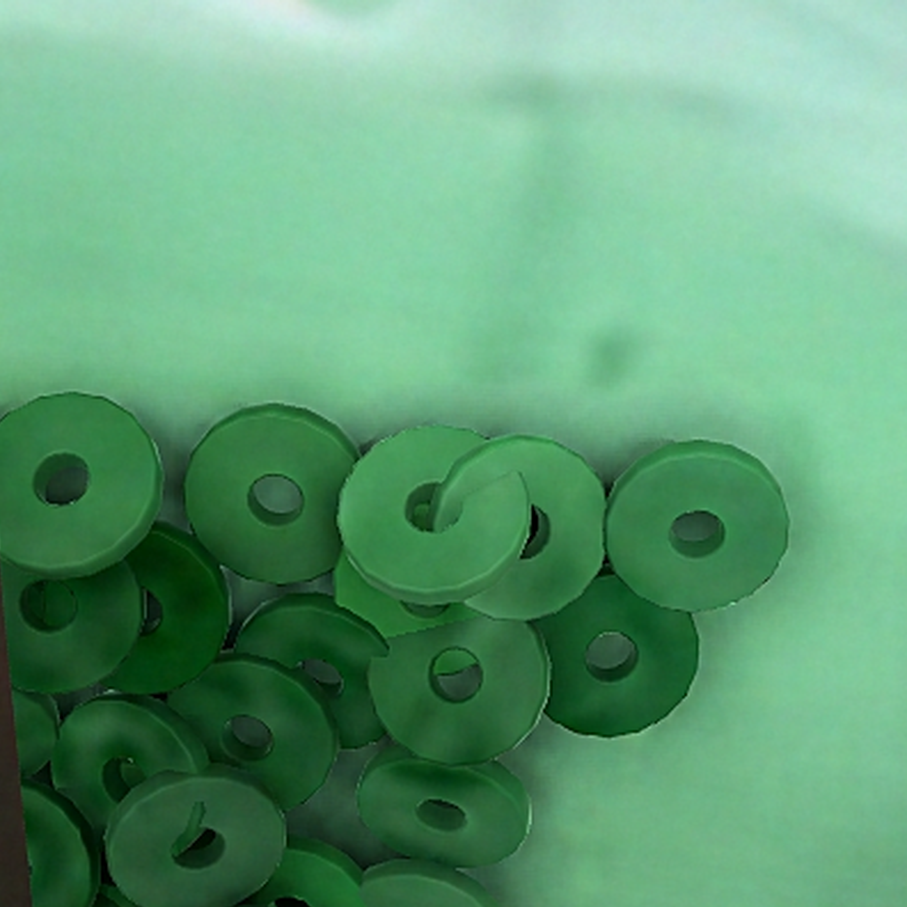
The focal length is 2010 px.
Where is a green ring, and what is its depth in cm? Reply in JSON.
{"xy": [289, 548], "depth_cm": 10.9}
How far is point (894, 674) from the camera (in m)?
0.116
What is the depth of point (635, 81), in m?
0.101
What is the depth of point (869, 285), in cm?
10.6
